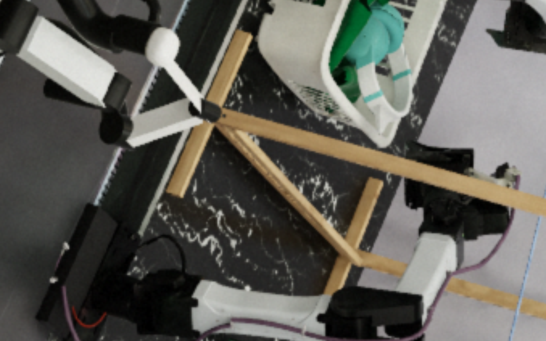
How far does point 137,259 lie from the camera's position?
4.32 metres

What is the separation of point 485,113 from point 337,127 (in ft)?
1.20

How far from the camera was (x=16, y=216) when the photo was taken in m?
4.01

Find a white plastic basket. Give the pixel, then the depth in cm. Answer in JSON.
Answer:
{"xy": [279, 34], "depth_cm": 441.8}

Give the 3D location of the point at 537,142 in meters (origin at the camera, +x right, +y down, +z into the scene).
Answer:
(0.444, -0.047, 4.972)

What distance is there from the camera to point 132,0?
162.68 inches

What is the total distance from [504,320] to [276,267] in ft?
1.38

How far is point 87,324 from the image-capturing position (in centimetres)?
418.7

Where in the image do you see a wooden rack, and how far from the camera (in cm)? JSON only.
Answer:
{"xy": [397, 166], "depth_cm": 421.9}

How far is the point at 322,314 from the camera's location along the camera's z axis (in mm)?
4075

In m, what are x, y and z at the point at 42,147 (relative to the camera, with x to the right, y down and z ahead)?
(-0.312, -0.032, 4.020)

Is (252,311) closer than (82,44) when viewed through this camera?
No

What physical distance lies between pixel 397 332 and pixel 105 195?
1.496 ft

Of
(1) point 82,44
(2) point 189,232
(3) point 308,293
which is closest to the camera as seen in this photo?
(1) point 82,44

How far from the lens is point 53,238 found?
4.10m

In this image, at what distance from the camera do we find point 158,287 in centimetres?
413.8

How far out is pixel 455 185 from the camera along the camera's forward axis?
4.17 meters

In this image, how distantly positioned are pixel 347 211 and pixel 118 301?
79.8 cm
